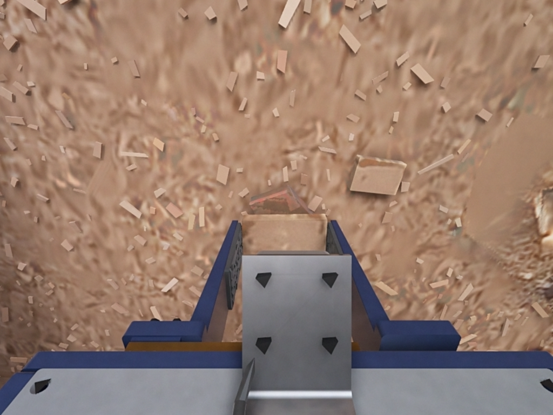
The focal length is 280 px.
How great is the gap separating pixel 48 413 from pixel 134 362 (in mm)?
20

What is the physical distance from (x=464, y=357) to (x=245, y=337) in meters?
0.064

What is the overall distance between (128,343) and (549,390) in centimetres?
12.1

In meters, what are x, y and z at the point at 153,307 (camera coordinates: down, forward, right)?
(0.089, 0.248, -0.111)

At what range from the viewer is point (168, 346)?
0.088m

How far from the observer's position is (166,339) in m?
0.090

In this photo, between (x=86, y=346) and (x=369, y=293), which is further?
(x=86, y=346)

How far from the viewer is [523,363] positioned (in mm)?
78

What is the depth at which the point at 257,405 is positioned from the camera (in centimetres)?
6.6

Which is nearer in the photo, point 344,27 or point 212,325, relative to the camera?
point 212,325

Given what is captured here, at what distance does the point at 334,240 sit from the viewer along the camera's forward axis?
0.513 feet

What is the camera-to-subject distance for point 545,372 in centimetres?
7.6

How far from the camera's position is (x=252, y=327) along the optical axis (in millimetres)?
68

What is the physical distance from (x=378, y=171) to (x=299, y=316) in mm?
145

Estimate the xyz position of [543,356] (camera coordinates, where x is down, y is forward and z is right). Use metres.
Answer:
(0.043, 0.080, 0.077)

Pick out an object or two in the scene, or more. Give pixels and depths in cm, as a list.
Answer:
- wood offcut [367, 175]: 18.9 cm

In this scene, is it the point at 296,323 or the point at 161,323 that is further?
the point at 161,323

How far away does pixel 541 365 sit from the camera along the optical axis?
78mm
